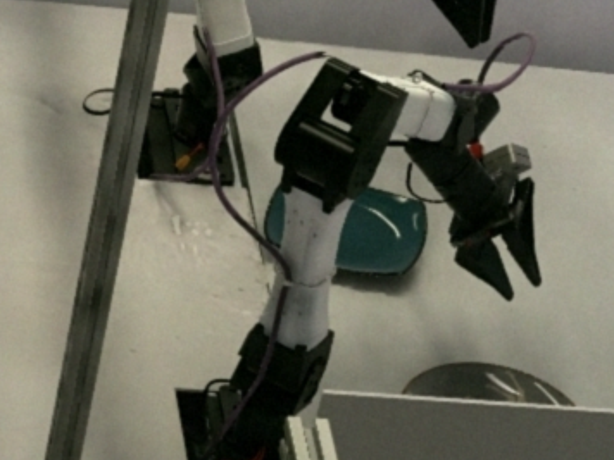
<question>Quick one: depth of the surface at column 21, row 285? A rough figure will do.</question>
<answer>4.3 m</answer>
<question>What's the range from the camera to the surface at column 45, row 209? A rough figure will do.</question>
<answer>4.4 m</answer>
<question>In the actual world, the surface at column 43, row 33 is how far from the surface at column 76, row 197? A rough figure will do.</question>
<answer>0.4 m</answer>
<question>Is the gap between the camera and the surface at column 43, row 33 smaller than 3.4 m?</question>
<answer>no</answer>
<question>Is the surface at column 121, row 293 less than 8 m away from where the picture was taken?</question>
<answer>yes</answer>
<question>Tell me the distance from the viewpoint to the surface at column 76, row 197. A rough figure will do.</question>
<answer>4.5 m</answer>
